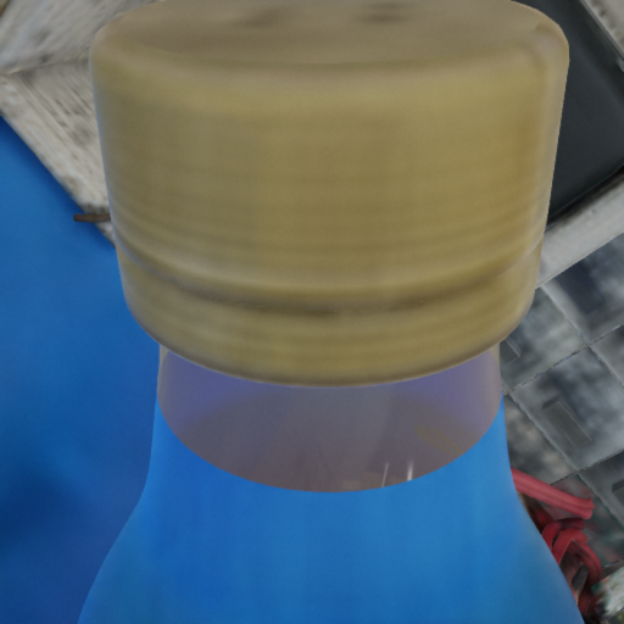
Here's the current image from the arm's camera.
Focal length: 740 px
Quick check: how far is the point at (479, 327) from the point at (393, 87) in meters? Just the number.
0.016
How far is the point at (541, 513) from where the picture was taken in meters? Just the number.
0.426
Distance between the point at (72, 118) and the point at (258, 484) please
[meters] Just the number.
0.362
Measure the straight-line distance from the point at (541, 513) to the point at (579, 95). [meters] Just the number.
0.250
For the point at (393, 87) and the point at (619, 227), which is farther from the camera?
point at (619, 227)
From this vantage point, how far off is the point at (579, 95) in meters? Just the number.
0.275
Say whether the point at (72, 118) sits closer to the lens than the point at (258, 484) does. True or false?
false
The point at (479, 327) is how far from the camera in meters? Just the number.
0.044
